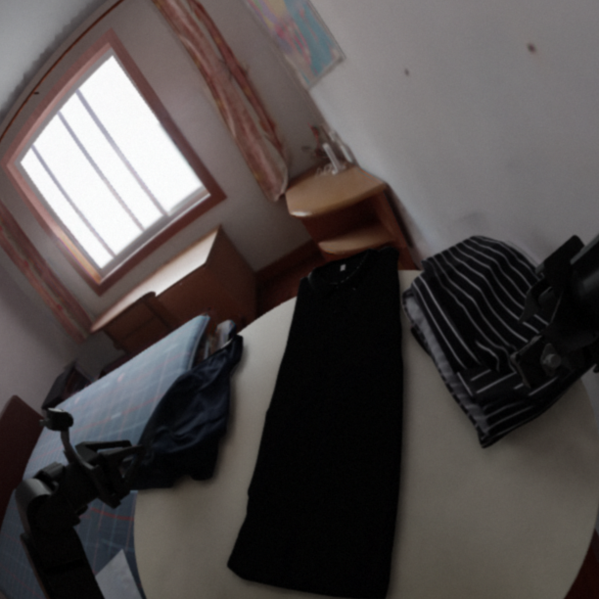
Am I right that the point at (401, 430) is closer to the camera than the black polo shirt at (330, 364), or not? yes
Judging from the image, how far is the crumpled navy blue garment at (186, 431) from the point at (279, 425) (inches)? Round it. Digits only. 8
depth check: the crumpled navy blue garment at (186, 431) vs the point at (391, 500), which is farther crumpled navy blue garment at (186, 431)
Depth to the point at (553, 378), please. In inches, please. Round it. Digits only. 9
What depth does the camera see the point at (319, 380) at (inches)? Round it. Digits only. 20
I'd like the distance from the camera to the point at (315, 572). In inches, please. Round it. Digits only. 10
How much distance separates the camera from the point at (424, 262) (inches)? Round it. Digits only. 19
